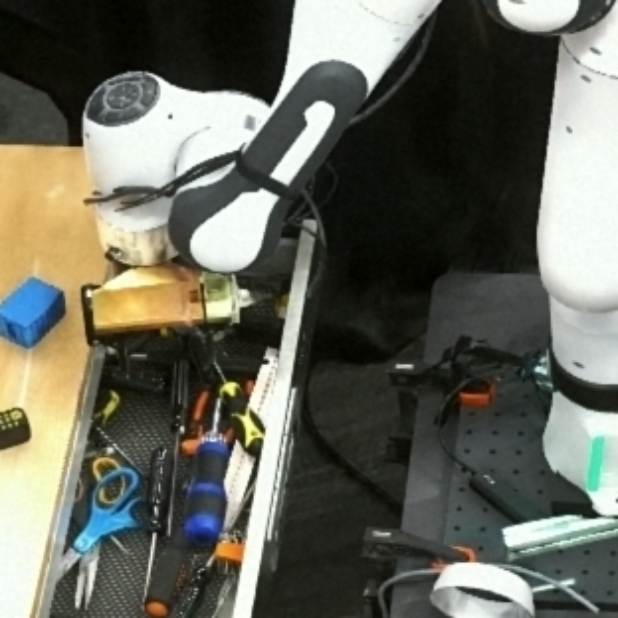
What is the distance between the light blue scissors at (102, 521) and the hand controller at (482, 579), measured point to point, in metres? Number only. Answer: 0.41
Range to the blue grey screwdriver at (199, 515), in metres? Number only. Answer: 4.24
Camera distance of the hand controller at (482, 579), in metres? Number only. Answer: 4.09
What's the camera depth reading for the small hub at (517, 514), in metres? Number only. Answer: 4.23
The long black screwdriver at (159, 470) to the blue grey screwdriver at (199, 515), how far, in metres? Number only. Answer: 0.09
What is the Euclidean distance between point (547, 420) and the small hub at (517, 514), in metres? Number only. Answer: 0.14
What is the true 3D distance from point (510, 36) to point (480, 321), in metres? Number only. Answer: 0.93
